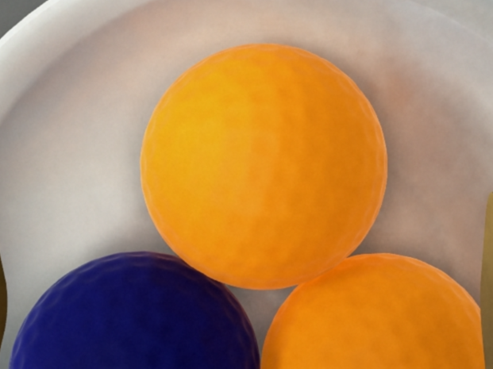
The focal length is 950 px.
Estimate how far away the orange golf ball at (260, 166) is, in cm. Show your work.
True size ≈ 3.7 cm
Edge pixels: (140, 166), (387, 166)
Apparent size = 387 - 140 = 247 px
Distance = focal length * true size / apparent size = 950 * 3.7 / 247 = 14.2 cm
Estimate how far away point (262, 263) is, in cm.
13.6
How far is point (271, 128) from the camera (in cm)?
13.2
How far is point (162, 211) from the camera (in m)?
0.138
